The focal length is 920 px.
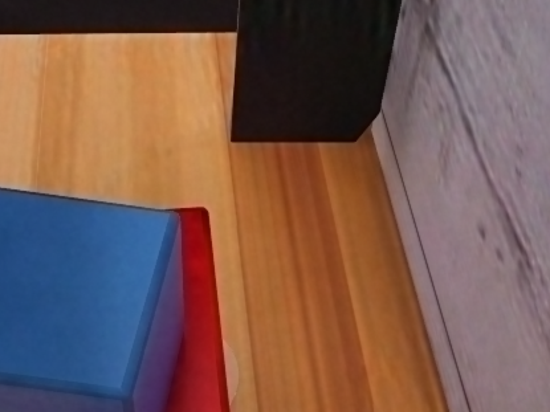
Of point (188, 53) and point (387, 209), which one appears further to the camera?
point (188, 53)

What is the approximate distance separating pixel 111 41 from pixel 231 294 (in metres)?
0.119

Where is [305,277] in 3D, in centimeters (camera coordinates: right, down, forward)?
(0.9, 2.1, 26.7)

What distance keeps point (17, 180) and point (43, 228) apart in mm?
170

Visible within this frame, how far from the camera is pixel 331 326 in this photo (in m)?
0.256

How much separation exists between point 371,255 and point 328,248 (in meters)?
0.013

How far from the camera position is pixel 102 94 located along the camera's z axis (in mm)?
313

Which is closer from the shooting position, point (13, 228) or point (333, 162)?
point (13, 228)

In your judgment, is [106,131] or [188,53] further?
[188,53]

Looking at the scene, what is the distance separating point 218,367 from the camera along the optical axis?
14.2 cm

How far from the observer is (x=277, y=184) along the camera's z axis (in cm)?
29.0

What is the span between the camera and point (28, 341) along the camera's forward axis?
110 mm

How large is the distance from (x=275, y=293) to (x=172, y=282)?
137 mm

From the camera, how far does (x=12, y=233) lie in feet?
0.396

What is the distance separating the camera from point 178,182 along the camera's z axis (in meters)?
0.288

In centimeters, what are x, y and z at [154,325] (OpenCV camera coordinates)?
(-1.5, 1.5, 11.6)

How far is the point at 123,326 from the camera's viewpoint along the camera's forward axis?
112mm

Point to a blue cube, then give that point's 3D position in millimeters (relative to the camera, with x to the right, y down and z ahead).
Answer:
[82, 375], at (-22, 19, 108)
